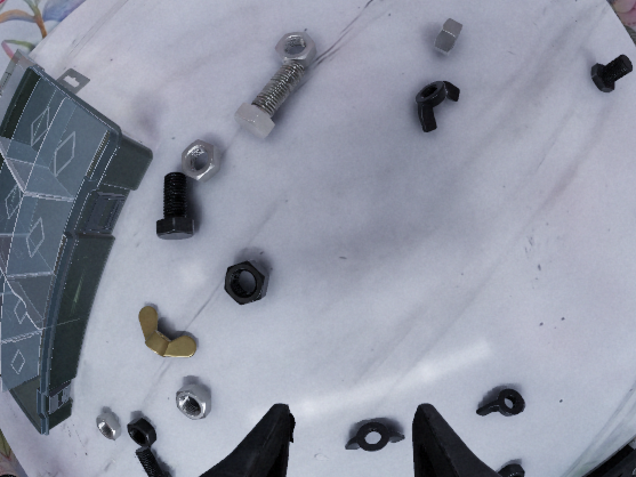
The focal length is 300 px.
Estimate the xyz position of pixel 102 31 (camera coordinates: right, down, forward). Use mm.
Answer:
(-228, -211, 197)

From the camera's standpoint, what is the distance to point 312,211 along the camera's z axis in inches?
6.77

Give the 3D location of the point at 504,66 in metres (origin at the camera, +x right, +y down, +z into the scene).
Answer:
(0.131, -0.122, 0.157)

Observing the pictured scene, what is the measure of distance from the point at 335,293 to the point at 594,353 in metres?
0.216

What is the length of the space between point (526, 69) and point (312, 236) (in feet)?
0.655

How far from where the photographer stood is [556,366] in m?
0.153

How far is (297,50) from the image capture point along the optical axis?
0.568 ft

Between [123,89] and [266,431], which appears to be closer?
[266,431]

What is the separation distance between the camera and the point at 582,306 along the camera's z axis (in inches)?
5.94

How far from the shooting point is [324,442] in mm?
172

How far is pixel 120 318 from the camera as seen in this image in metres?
0.189

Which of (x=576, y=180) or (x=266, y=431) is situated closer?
(x=266, y=431)

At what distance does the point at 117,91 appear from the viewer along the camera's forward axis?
0.625ft

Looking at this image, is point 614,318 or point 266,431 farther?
point 614,318

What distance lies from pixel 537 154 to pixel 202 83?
0.237 m

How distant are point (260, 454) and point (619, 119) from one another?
0.323 metres

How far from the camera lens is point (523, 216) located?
157mm

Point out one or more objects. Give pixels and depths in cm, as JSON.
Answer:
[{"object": "grey compartment container", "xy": [23, 217], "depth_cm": 14.2}, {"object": "silver screw", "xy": [275, 87], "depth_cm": 15.8}, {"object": "black hex nut", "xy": [256, 272], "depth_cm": 16.3}, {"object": "black screw", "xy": [147, 462], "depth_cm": 17.5}, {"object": "silver nut", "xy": [444, 37], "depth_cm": 14.3}]
